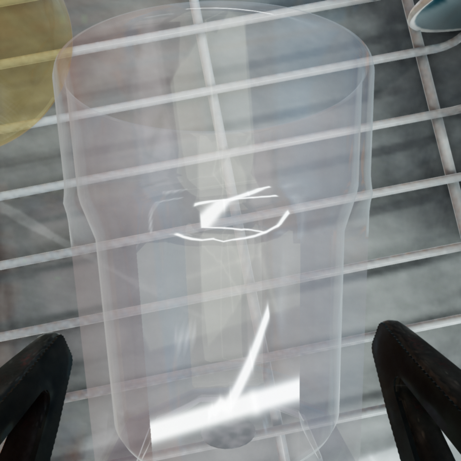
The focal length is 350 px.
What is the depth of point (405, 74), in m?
0.16
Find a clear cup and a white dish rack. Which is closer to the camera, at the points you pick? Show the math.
Clear cup: pixel (189, 153), depth ≈ 5.5 cm
White dish rack: pixel (419, 45), depth ≈ 13.6 cm
Compare the depths: 5.5 < 13.6
Closer to the camera: clear cup
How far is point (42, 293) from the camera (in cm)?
15.3
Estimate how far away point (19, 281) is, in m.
0.15
